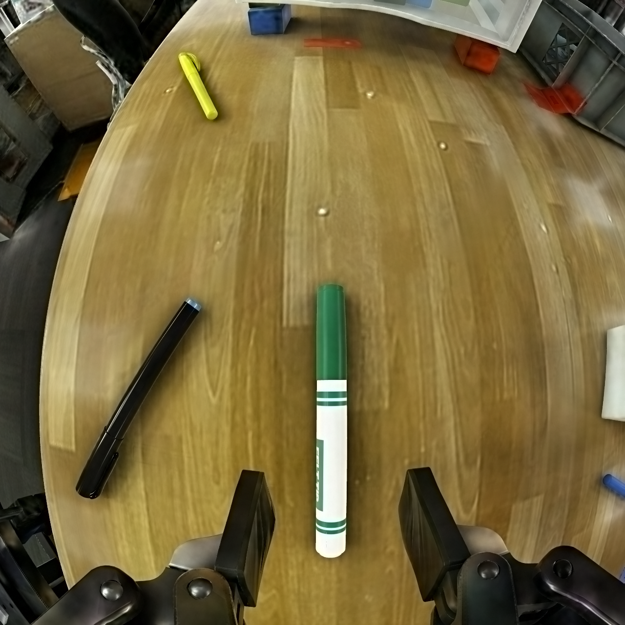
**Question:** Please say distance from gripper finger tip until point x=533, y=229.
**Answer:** 0.21 metres.

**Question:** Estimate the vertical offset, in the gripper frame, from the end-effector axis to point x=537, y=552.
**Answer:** Down: 0.11 metres.

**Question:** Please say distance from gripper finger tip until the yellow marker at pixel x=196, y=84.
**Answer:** 0.30 metres.

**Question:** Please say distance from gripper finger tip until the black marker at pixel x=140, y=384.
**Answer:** 0.11 metres.

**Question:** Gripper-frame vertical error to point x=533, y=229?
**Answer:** Up: 0.10 metres.

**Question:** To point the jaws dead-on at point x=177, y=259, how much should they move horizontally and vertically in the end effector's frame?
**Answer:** Left: 0.09 metres, up: 0.07 metres.

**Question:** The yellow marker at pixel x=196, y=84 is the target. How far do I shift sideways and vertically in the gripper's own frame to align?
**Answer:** Left: 0.11 metres, up: 0.23 metres.

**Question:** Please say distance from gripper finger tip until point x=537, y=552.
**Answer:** 0.18 metres.

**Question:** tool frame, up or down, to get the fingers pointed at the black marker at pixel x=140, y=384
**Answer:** Up.

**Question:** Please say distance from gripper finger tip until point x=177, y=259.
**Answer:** 0.15 metres.

